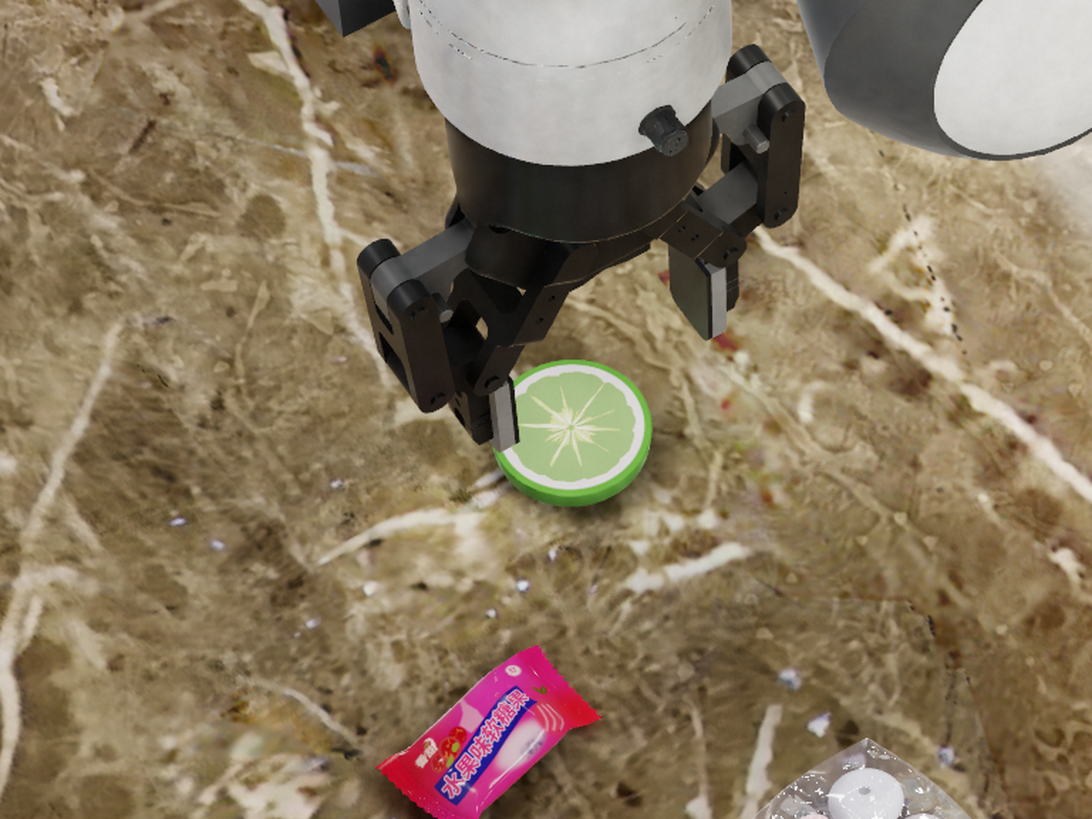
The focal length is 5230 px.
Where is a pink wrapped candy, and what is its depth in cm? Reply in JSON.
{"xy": [531, 694], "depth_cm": 156.8}
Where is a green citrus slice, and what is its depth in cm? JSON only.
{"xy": [560, 459], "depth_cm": 161.5}
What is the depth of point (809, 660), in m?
1.59
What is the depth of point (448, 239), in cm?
148.4
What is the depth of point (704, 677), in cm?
158.3
